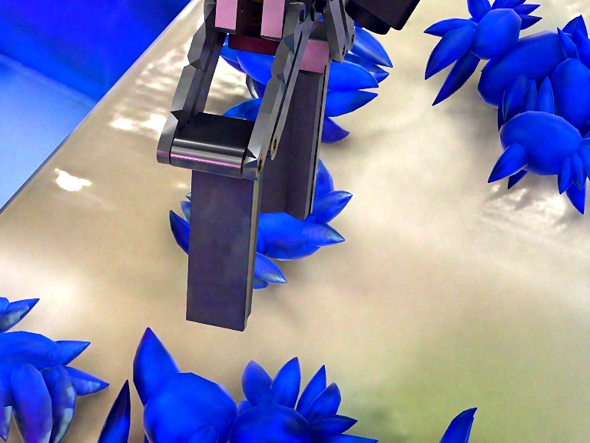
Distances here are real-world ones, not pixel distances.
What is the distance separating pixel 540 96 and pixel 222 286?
0.269m

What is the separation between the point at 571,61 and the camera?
2.077 ft

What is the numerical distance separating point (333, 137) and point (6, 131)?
605mm

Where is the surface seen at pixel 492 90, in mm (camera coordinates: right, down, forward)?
(103, -69, 649)

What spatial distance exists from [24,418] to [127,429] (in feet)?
0.151

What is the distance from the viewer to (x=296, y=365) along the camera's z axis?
0.518 meters

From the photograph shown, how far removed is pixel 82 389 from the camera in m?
0.528

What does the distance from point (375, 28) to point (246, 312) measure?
10.5cm

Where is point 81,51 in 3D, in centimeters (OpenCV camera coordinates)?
(-20.0, -16.0, 116.2)

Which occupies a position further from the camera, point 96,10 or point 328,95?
point 96,10

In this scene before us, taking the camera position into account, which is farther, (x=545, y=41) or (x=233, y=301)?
(x=545, y=41)

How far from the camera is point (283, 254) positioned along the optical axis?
1.906ft

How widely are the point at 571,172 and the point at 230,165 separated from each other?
0.264 m

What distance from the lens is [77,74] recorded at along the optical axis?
1.183m

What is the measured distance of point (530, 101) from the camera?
2.051 ft

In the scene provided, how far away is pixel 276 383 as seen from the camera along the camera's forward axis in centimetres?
50.7

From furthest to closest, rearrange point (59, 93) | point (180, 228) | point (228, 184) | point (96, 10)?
1. point (59, 93)
2. point (96, 10)
3. point (180, 228)
4. point (228, 184)

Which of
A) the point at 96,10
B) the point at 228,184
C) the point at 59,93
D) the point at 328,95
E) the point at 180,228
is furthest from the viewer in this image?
the point at 59,93

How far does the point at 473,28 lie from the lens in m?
0.646

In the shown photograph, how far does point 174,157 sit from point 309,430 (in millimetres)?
163

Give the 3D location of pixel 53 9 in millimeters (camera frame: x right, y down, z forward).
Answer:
(-225, -197, 1153)

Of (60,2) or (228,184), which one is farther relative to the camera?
(60,2)

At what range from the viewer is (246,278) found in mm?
411
